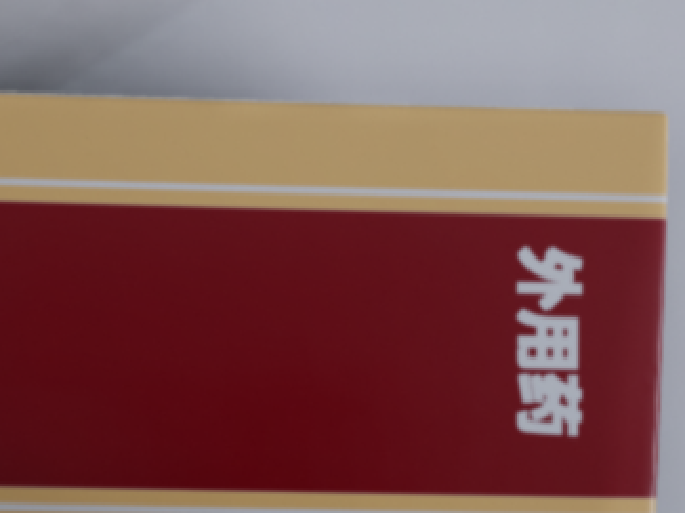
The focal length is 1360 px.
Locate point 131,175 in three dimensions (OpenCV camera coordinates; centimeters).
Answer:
(-1.6, -0.6, 10.2)

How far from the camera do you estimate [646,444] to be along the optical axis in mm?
104

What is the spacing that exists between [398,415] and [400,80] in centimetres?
6.5

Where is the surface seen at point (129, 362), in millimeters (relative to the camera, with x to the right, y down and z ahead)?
(-16, 8, 101)

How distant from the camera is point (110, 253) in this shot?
10.2 cm

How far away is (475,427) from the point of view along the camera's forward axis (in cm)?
10.3

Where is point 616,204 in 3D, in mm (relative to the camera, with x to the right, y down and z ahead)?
(21, -4, 105)

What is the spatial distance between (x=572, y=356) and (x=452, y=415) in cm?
1.0

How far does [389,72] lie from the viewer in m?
0.16

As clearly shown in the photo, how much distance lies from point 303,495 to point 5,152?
0.03 m

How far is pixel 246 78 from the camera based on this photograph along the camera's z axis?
158mm

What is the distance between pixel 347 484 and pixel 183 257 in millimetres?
21

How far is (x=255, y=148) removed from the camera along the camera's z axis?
103 mm

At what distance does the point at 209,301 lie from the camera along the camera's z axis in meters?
0.10

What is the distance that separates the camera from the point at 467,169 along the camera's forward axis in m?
0.10

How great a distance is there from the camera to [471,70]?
160 mm
